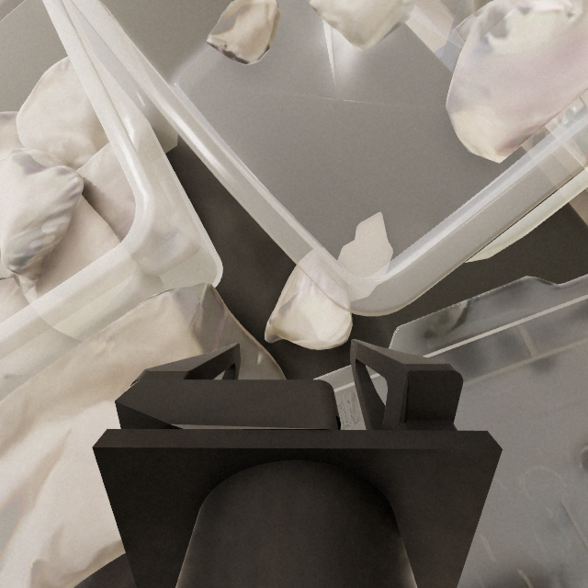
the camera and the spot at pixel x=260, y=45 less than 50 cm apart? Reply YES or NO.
YES

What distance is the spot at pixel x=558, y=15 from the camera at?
15.2 cm

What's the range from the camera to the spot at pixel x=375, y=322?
24.4 cm

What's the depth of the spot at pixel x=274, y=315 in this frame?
21.7 cm

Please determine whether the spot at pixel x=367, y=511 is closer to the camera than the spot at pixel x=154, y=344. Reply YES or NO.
YES

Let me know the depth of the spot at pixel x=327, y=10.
25.5 cm

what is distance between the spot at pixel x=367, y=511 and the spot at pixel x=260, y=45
37.3 cm

